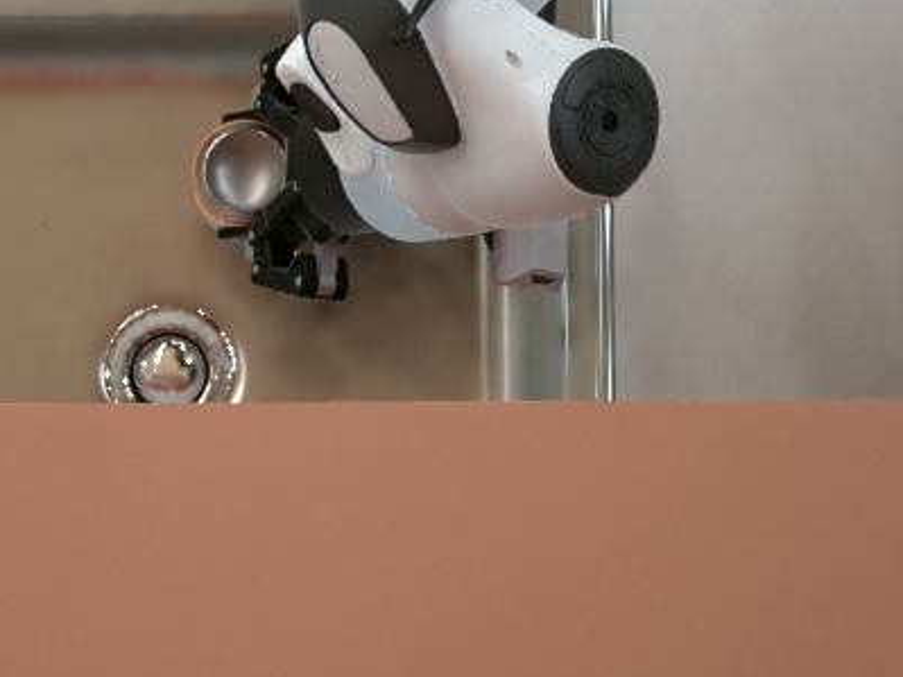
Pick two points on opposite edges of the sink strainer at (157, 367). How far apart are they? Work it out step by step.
True size ≈ 4.5 cm
Edges: (129, 367), (209, 367)
Size in the image = 209 - 129 = 80 px
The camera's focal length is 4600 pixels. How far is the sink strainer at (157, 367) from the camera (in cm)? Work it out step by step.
Depth = focal length * true size / size in the image = 4600 * 4.5 / 80 = 258.8 cm
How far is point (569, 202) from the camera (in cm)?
214.6
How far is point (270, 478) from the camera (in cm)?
148.5
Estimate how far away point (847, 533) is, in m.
1.478
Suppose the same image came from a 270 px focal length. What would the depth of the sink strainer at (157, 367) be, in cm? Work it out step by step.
Depth = focal length * true size / size in the image = 270 * 4.5 / 80 = 15.2 cm
